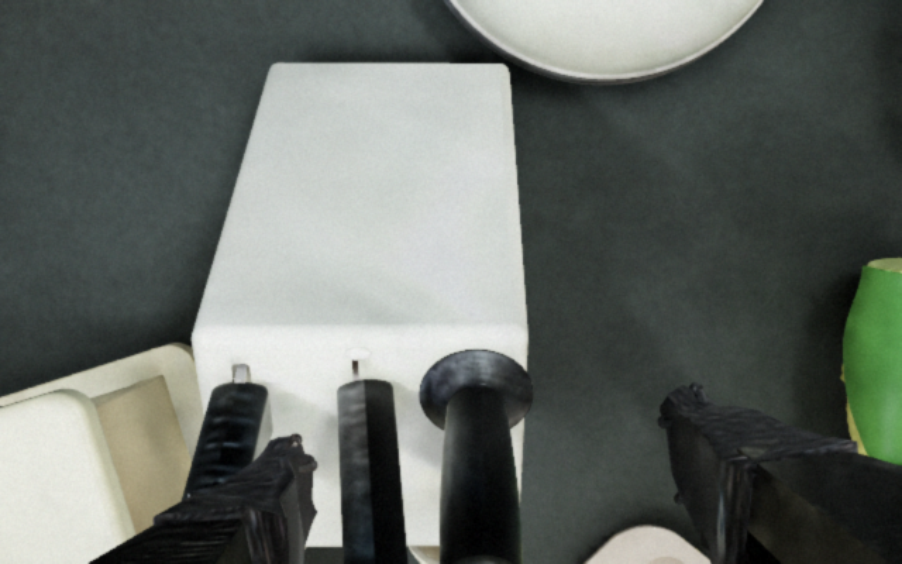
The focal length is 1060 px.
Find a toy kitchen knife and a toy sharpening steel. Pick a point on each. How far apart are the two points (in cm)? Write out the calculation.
Toy kitchen knife: at (362, 509), depth ≈ 19.5 cm
Toy sharpening steel: at (451, 394), depth ≈ 22.0 cm
Gap in the image plane ≈ 2.5 cm
Depth gap = 22.0 - 19.5 = 2.5 cm
Straight-line distance = √(gap in the image plane² + depth gap²) = √(2.5² + 2.5²) = 3.5 cm
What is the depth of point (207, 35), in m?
0.350
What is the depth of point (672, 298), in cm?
35.4
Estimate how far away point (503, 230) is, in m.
0.249
